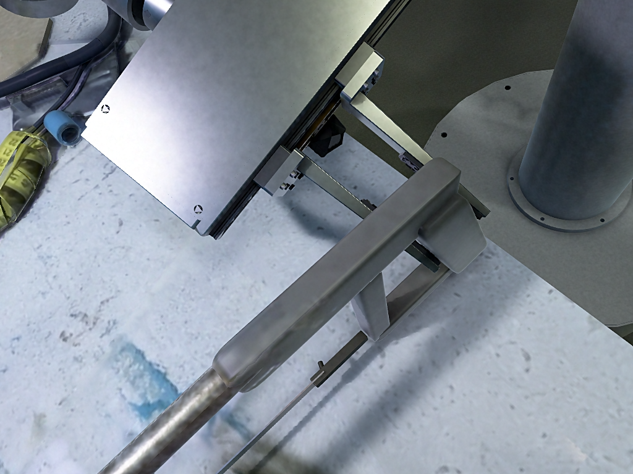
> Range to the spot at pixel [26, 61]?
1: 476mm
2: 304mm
1
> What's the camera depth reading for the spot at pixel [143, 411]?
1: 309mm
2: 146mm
1
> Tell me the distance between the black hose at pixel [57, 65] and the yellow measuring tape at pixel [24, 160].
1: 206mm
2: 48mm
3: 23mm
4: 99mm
4
